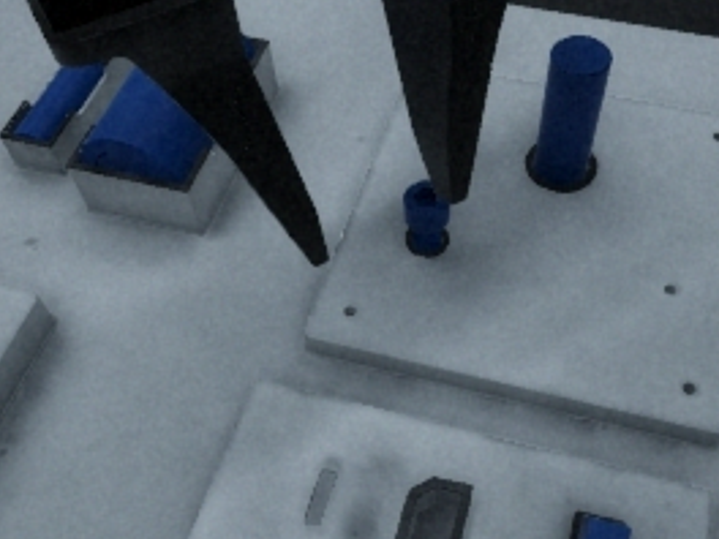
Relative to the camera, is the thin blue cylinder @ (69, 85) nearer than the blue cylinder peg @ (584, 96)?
no
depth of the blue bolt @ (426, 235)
about 23.6 centimeters
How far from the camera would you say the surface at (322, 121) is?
about 28.6 centimeters
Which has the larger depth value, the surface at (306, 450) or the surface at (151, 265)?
the surface at (151, 265)
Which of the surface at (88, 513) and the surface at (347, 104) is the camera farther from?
the surface at (347, 104)
